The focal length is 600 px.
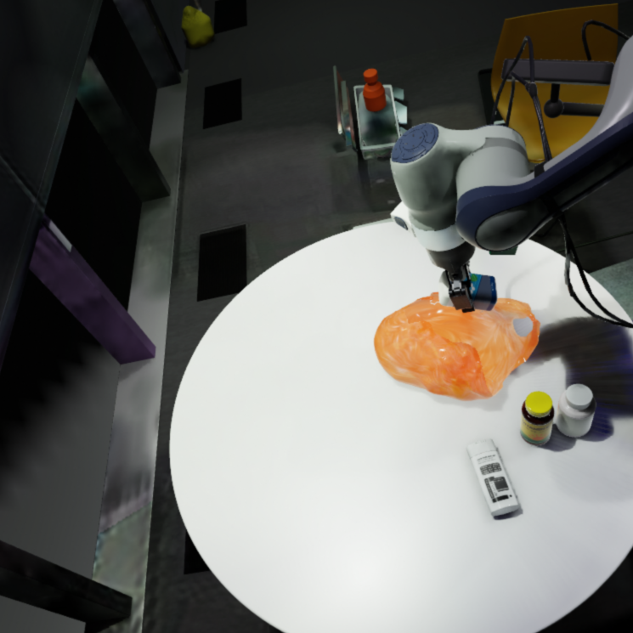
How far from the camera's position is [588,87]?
2.007 m

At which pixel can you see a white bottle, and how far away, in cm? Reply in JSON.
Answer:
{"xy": [578, 421], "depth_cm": 94.8}

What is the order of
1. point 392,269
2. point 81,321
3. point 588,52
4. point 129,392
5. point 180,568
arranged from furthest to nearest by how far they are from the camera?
point 129,392
point 81,321
point 180,568
point 392,269
point 588,52

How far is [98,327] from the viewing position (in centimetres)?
243.4

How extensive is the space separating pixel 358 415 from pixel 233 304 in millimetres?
416

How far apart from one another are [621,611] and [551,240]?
1435 mm

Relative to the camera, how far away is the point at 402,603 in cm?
90.2

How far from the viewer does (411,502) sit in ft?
3.254

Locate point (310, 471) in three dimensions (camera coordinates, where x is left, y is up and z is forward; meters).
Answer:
(0.011, -0.276, 1.067)

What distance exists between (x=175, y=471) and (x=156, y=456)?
1307 millimetres

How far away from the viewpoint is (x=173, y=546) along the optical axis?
6.993 feet

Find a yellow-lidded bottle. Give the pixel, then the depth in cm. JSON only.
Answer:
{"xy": [537, 435], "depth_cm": 97.0}

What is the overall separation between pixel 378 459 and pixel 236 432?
281 millimetres

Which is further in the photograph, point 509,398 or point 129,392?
point 129,392

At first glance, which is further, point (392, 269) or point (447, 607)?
point (392, 269)

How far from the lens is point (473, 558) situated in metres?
0.917

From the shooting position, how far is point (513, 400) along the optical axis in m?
1.061

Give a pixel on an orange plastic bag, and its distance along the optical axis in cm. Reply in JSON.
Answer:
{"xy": [460, 362], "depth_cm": 102.1}

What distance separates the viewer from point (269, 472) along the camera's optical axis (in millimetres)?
1084

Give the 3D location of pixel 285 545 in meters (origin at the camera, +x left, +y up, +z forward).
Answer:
(0.051, -0.379, 0.997)
